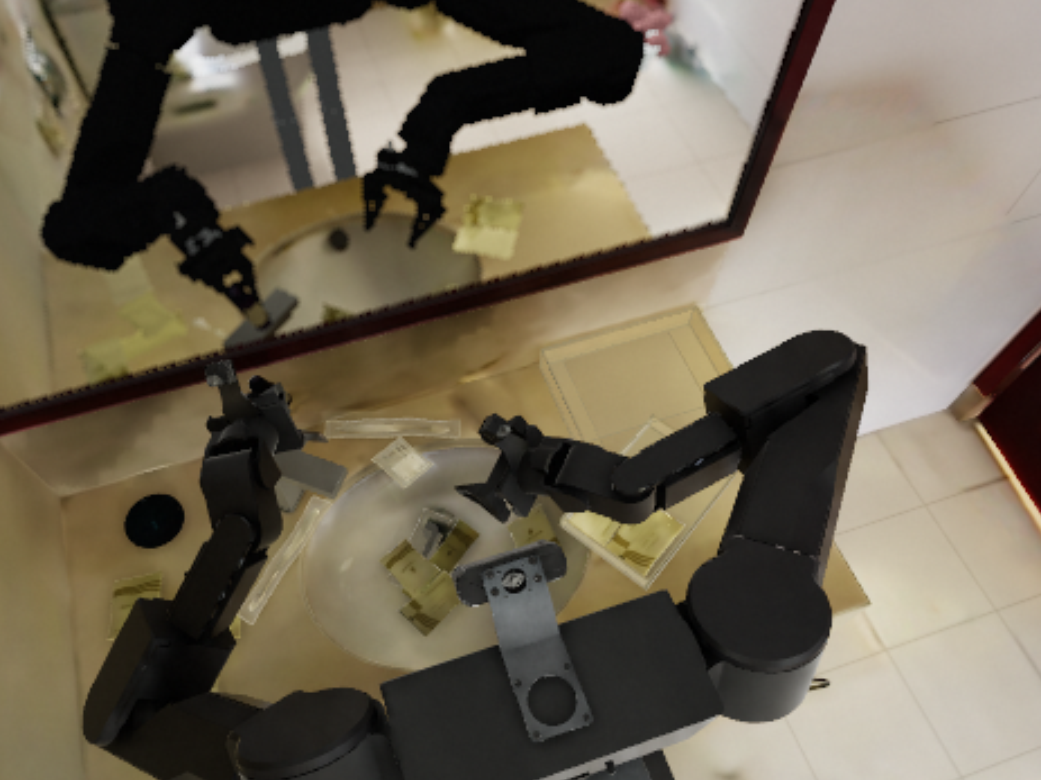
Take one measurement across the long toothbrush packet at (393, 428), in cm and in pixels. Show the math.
True span ≈ 21.2 cm
Edge pixels: (326, 428), (460, 428)
Span in the image = 460 − 326 = 134 px
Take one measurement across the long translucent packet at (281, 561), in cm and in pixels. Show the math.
True span ≈ 20.9 cm
Edge pixels: (243, 620), (322, 499)
Span in the image = √((322 − 243)² + (620 − 499)²) = 145 px
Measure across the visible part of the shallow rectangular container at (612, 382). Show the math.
True span ≈ 28.1 cm
Edge pixels: (555, 406), (717, 338)
Span in the image = √((717 − 555)² + (406 − 338)²) = 176 px
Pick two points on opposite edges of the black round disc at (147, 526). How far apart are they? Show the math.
True span ≈ 8.7 cm
Edge pixels: (132, 542), (176, 499)
Span in the image = √((176 − 132)² + (542 − 499)²) = 62 px
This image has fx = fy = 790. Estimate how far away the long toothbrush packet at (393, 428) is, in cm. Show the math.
Depth = focal length × true span ÷ span in the image = 790 × 21.2 ÷ 134 = 125.0 cm
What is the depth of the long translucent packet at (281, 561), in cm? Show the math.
Depth = focal length × true span ÷ span in the image = 790 × 20.9 ÷ 145 = 113.9 cm
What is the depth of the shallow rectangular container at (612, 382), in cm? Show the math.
Depth = focal length × true span ÷ span in the image = 790 × 28.1 ÷ 176 = 126.1 cm
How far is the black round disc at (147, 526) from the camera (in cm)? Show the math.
Depth = focal length × true span ÷ span in the image = 790 × 8.7 ÷ 62 = 110.9 cm
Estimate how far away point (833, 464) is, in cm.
79.2
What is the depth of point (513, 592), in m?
0.653
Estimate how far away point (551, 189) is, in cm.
97.7
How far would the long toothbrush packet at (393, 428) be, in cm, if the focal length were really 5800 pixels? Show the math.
Depth = focal length × true span ÷ span in the image = 5800 × 21.2 ÷ 134 = 917.6 cm
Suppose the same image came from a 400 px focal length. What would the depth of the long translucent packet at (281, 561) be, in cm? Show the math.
Depth = focal length × true span ÷ span in the image = 400 × 20.9 ÷ 145 = 57.7 cm
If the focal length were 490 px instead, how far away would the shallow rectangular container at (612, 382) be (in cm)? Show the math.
Depth = focal length × true span ÷ span in the image = 490 × 28.1 ÷ 176 = 78.2 cm
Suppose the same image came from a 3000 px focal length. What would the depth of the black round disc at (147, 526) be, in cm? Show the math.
Depth = focal length × true span ÷ span in the image = 3000 × 8.7 ÷ 62 = 421.0 cm
